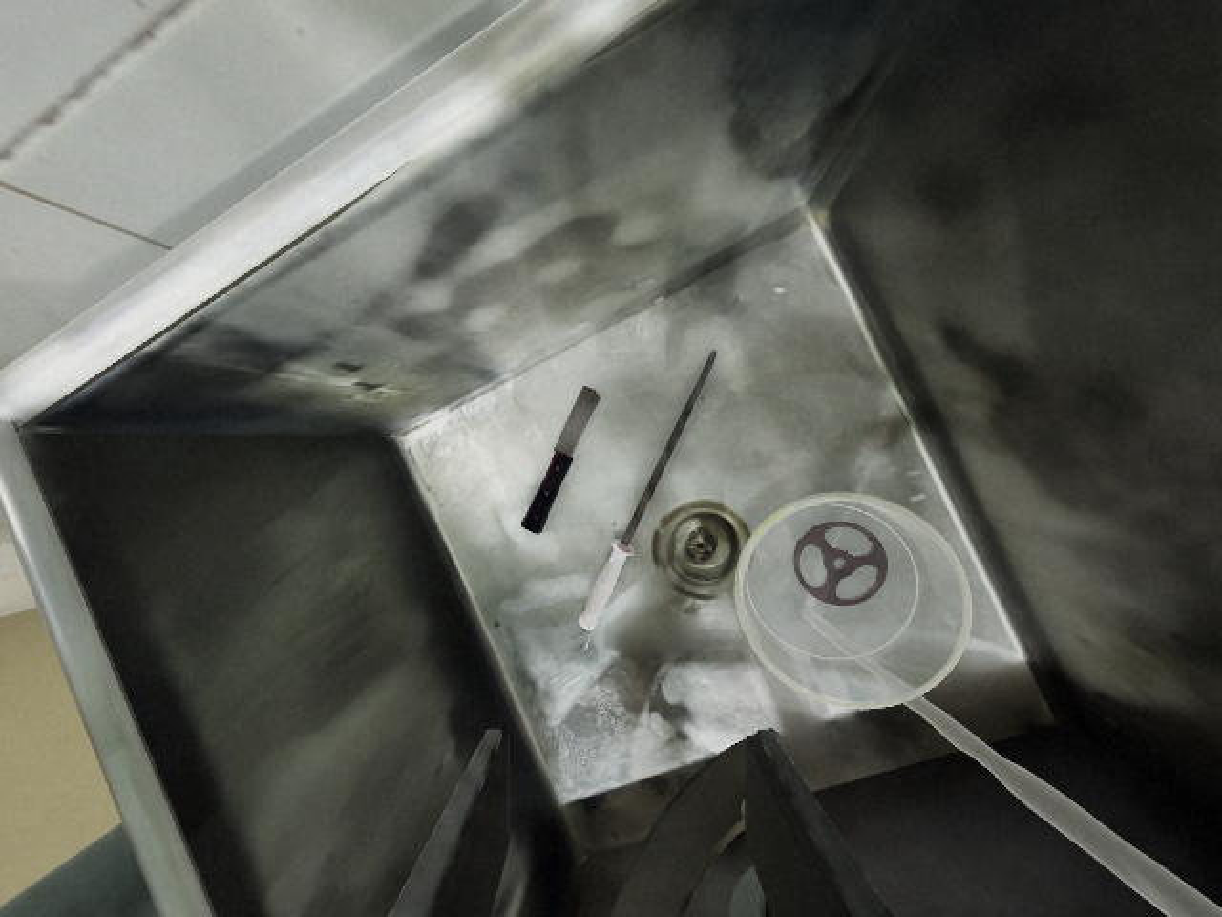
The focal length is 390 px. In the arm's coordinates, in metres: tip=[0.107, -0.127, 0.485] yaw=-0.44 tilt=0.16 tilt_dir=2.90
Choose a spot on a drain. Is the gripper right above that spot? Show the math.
Drain: at (703, 558)
Spot straight below the gripper: (664, 512)
Gap right in the image: about 0.052 m
Gap up in the image: about -0.066 m
Image right, in the arm's axes = (cos(yaw), sin(yaw)) = (cos(-0.44), sin(-0.44)) = (0.905, -0.426)
Image up, in the arm's axes = (-sin(yaw), cos(yaw)) = (0.426, 0.905)
Move = gap right * image right + gap up * image up = 0.052 * (0.905, -0.426) + (-0.066) * (0.426, 0.905) = (0.019, -0.082) m
Goal = tip + move = (0.107, -0.127) + (0.019, -0.082) = (0.126, -0.209) m
Length of the move = sqrt(0.019^2 + (-0.082)^2) = 0.084 m
Lined up (within 0.02 m)? 0.084 >= 0.02, so no
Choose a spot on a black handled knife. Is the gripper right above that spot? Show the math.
Black handled knife: at (560, 470)
Spot straight below the gripper: (664, 512)
Gap right in the image: about -0.131 m
Gap up in the image: about 0.055 m
Image right, in the arm's axes = (cos(yaw), sin(yaw)) = (cos(-0.44), sin(-0.44)) = (0.905, -0.426)
Image up, in the arm's axes = (-sin(yaw), cos(yaw)) = (0.426, 0.905)
Move = gap right * image right + gap up * image up = -0.131 * (0.905, -0.426) + 0.055 * (0.426, 0.905) = (-0.095, 0.106) m
Goal = tip + move = (0.107, -0.127) + (-0.095, 0.106) = (0.012, -0.021) m
Length of the move = sqrt((-0.095)^2 + 0.106^2) = 0.142 m
Lined up (within 0.02 m)? 0.142 >= 0.02, so no
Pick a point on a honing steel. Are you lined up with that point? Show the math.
Honing steel: at (598, 597)
Spot straight below the gripper: (664, 512)
Gap right in the image: about -0.080 m
Gap up in the image: about -0.102 m
Image right, in the arm's axes = (cos(yaw), sin(yaw)) = (cos(-0.44), sin(-0.44)) = (0.905, -0.426)
Image up, in the arm's axes = (-sin(yaw), cos(yaw)) = (0.426, 0.905)
Move = gap right * image right + gap up * image up = -0.080 * (0.905, -0.426) + (-0.102) * (0.426, 0.905) = (-0.116, -0.058) m
Goal = tip + move = (0.107, -0.127) + (-0.116, -0.058) = (-0.009, -0.185) m
Length of the move = sqrt((-0.116)^2 + (-0.058)^2) = 0.130 m
Lined up (within 0.02 m)? 0.130 >= 0.02, so no
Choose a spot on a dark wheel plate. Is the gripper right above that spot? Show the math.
Dark wheel plate: at (821, 591)
Spot straight below the gripper: (664, 512)
Gap right in the image: about 0.184 m
Gap up in the image: about -0.083 m
Image right, in the arm's axes = (cos(yaw), sin(yaw)) = (cos(-0.44), sin(-0.44)) = (0.905, -0.426)
Image up, in the arm's axes = (-sin(yaw), cos(yaw)) = (0.426, 0.905)
Move = gap right * image right + gap up * image up = 0.184 * (0.905, -0.426) + (-0.083) * (0.426, 0.905) = (0.131, -0.153) m
Goal = tip + move = (0.107, -0.127) + (0.131, -0.153) = (0.238, -0.280) m
Length of the move = sqrt(0.131^2 + (-0.153)^2) = 0.201 m
Lined up (within 0.02 m)? 0.201 >= 0.02, so no
